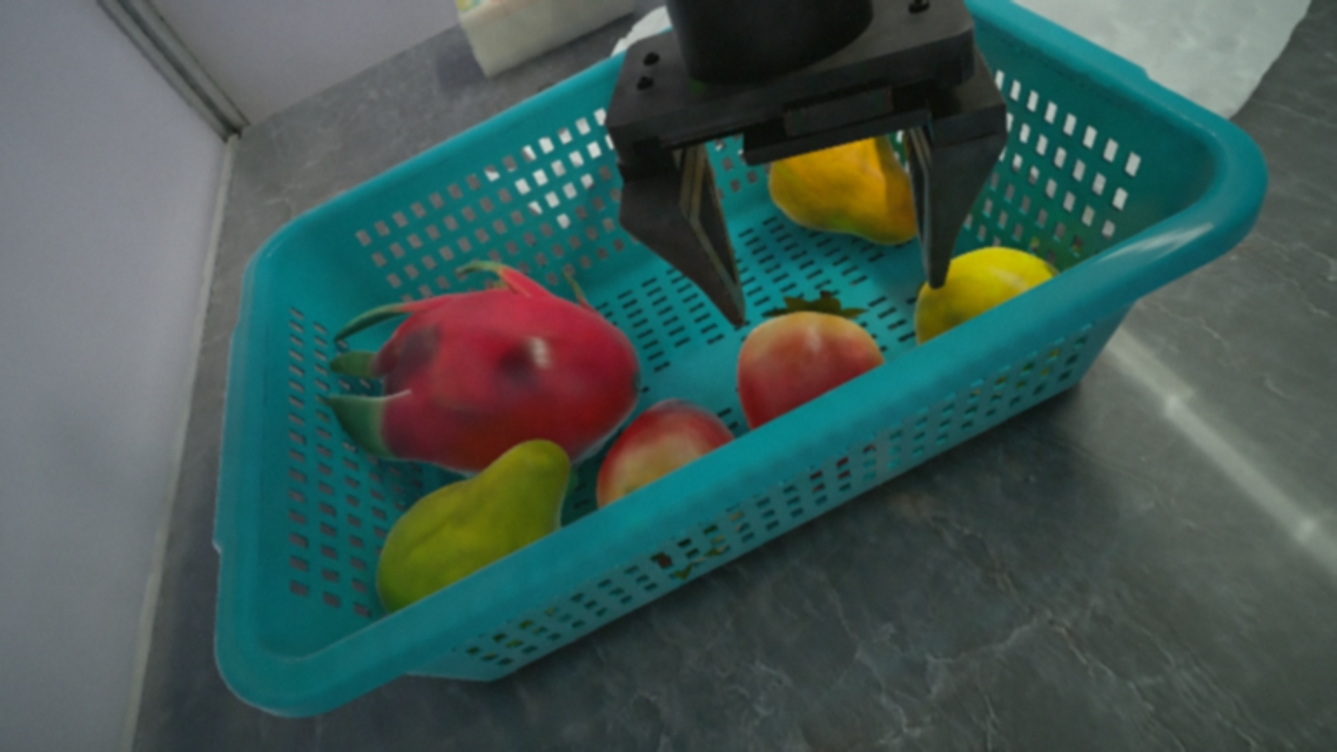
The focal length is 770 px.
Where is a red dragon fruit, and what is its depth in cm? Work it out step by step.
Location: (488, 347)
Edges: (462, 476), (503, 264)
Span in the image = √((503 - 462)² + (476 - 264)²) = 216 px
True span ≈ 9.6 cm
Distance from the camera = focal length × true span / span in the image = 770 × 9.6 / 216 = 34.2 cm
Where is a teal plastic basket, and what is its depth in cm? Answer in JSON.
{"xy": [322, 275], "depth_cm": 39.9}
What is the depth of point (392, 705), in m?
0.327
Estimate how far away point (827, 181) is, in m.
0.375
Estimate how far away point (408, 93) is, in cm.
71.3
